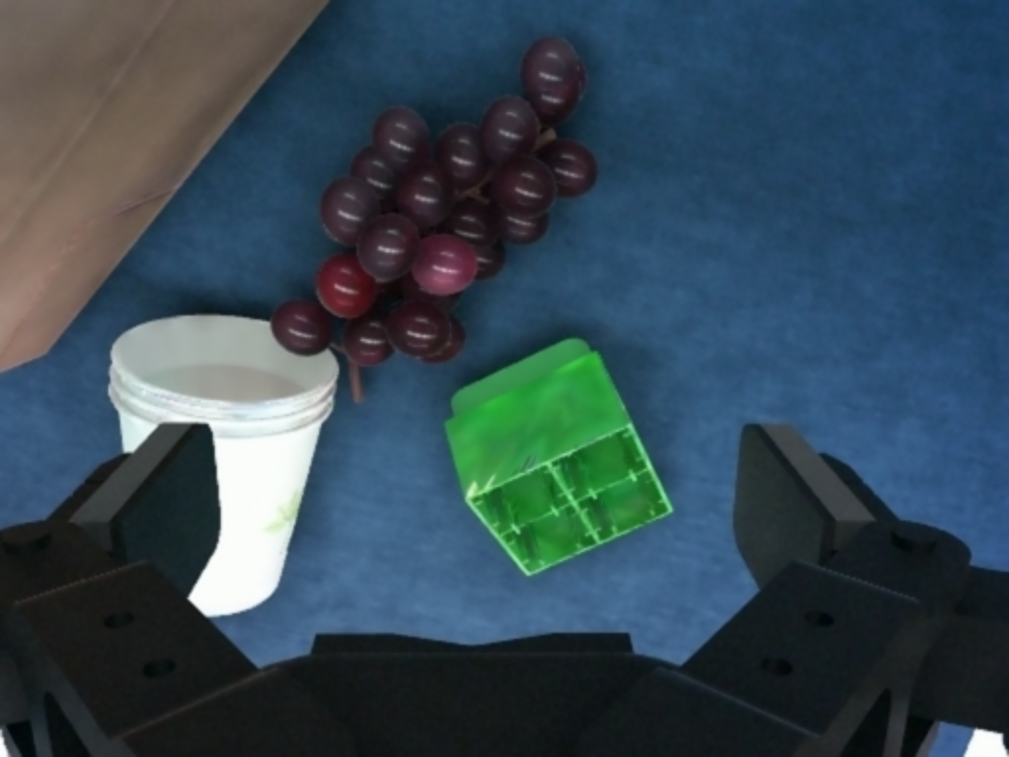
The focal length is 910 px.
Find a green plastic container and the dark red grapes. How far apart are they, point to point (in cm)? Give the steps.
Green plastic container: at (578, 436), depth: about 31.0 cm
Dark red grapes: at (503, 207), depth: about 31.2 cm
Offset in the image plane: about 8.2 cm
Depth offset = 31.2 - 31.0 = 0.2 cm
Total distance = sqrt(offset in the image plane^2 + depth offset^2) = sqrt(8.2^2 + 0.2^2) = 8.2 cm
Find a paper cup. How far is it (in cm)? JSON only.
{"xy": [172, 363], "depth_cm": 34.5}
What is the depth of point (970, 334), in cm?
35.8
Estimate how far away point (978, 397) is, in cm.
36.4
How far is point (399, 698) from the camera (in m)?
0.079
